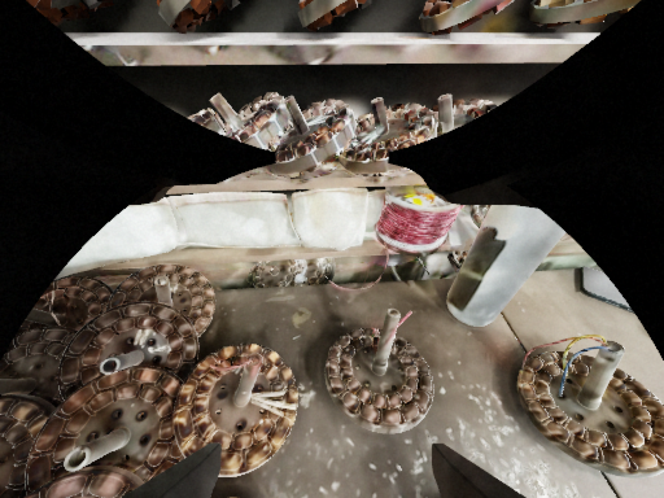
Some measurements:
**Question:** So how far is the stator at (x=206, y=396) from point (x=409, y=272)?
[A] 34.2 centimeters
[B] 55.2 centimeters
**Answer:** B

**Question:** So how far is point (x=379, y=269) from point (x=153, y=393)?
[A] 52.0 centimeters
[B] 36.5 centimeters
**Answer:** A

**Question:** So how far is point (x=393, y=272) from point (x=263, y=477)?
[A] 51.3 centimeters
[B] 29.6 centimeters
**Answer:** A

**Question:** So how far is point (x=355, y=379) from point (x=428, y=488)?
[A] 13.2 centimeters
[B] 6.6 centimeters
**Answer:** A

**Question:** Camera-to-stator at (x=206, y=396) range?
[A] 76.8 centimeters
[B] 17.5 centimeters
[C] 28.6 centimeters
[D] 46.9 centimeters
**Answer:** C

